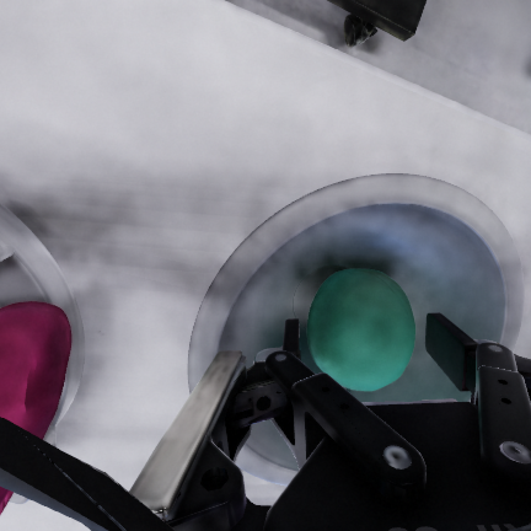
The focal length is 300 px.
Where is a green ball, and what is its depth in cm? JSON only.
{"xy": [380, 343], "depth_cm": 13.6}
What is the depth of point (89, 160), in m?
0.091
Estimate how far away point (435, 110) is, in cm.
11.0
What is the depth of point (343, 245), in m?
0.180
